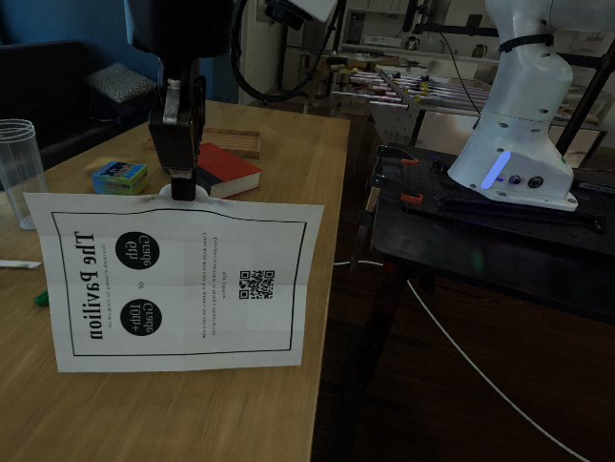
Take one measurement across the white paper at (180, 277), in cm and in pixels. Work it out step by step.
Physical size: about 28.0 cm
Opposite edges: (47, 284), (309, 271)
Apparent size = sqrt((309 - 47)^2 + (284 - 271)^2) = 262 px
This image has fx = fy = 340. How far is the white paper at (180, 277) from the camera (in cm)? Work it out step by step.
Depth = focal length * physical size / apparent size = 340 * 28.0 / 262 = 36.3 cm
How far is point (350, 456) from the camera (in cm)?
96.8
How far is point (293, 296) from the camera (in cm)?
39.4
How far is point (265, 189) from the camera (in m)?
0.883
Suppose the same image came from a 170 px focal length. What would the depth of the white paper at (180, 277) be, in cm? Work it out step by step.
Depth = focal length * physical size / apparent size = 170 * 28.0 / 262 = 18.2 cm
